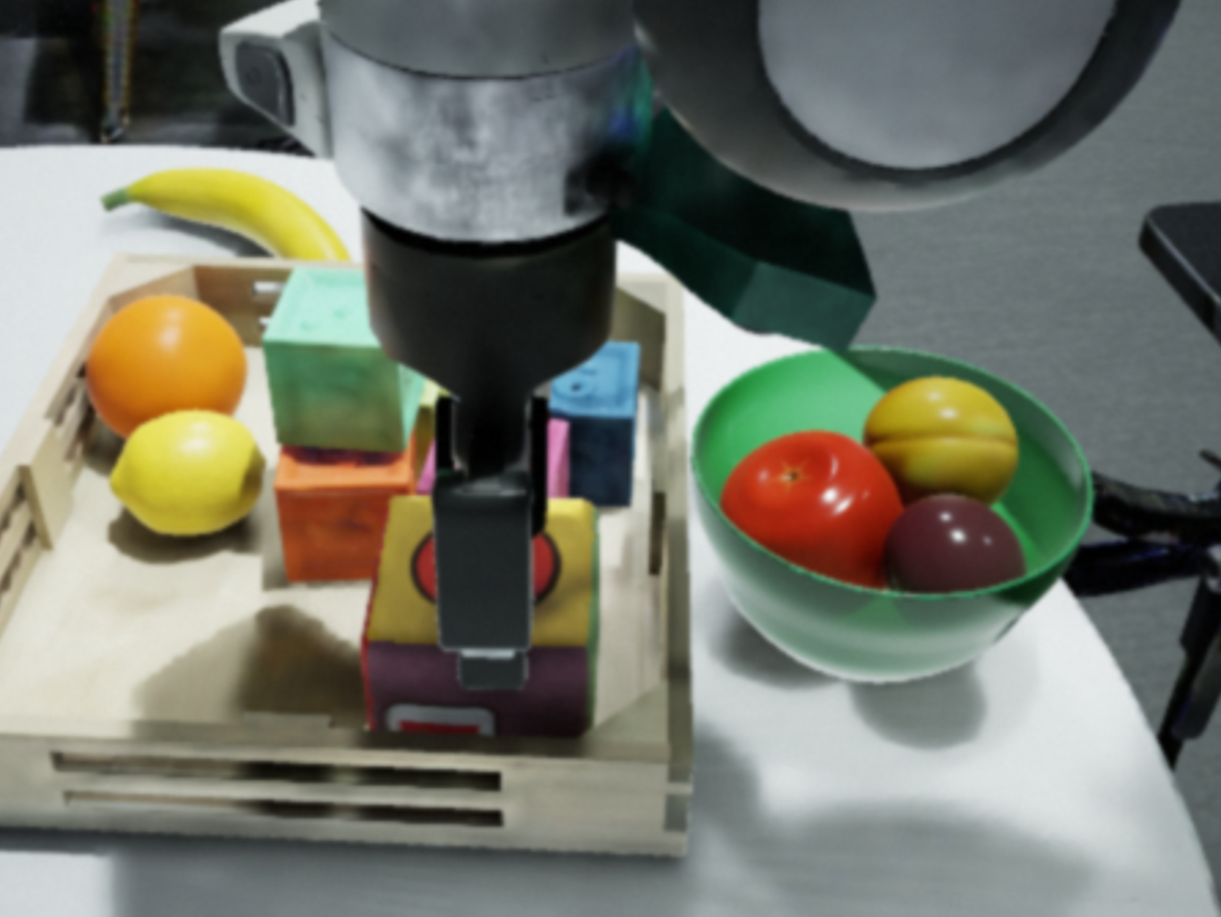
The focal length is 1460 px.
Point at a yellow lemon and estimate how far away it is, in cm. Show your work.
Position in the image: (168, 453)
Edge pixels: (112, 472), (265, 472)
Span in the image = 265 − 112 = 153 px
Actual span ≈ 6.2 cm
Depth = focal length × actual span ÷ span in the image = 1460 × 6.2 ÷ 153 = 59.2 cm
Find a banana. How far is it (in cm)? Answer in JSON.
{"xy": [184, 190], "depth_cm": 82.0}
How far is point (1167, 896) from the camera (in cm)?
51.2
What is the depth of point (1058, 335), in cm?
209.1
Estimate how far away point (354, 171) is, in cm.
38.5
